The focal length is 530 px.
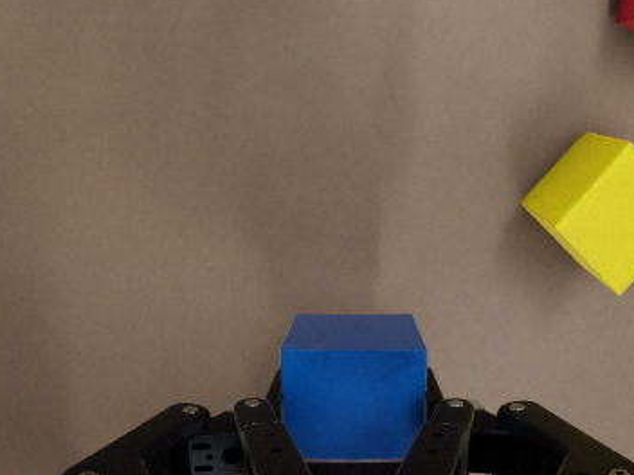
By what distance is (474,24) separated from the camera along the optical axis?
0.224 m

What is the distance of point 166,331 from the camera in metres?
0.280

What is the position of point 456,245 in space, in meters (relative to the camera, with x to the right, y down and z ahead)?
(0.068, 0.005, 0.254)

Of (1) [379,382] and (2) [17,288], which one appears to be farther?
(2) [17,288]

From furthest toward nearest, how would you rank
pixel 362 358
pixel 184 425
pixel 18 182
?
pixel 18 182 > pixel 362 358 > pixel 184 425

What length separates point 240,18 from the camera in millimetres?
229

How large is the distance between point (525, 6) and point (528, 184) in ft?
0.284

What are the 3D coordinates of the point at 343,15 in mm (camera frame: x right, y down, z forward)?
(11, -100, 226)

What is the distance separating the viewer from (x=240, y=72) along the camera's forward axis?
0.237 meters

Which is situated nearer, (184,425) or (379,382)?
(184,425)

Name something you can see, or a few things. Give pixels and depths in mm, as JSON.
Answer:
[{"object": "yellow block", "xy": [618, 209], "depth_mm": 196}]

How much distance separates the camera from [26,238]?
27.3 cm

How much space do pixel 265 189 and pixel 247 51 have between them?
6.6cm

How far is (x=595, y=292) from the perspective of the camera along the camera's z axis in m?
0.258

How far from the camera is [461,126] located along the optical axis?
0.781ft

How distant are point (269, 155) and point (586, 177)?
14.3cm

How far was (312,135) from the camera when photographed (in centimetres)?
24.3

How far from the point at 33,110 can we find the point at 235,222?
125mm
